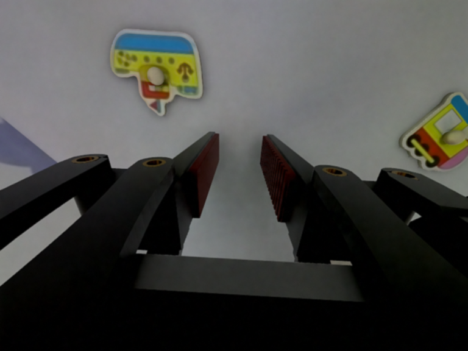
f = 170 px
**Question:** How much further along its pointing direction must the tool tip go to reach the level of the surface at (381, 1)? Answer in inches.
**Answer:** 2.0 inches ahead.

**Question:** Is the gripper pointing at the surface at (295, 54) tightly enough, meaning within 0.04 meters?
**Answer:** no

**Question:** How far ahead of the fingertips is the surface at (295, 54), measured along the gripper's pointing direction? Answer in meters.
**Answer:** 0.051 meters.

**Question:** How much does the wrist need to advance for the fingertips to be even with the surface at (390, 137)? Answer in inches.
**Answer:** The surface at (390, 137) is 2.0 inches ahead.

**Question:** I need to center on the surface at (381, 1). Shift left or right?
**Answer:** Right for the surface at (381, 1).

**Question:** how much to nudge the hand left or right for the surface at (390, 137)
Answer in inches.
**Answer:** Something like 5.8 inches right.

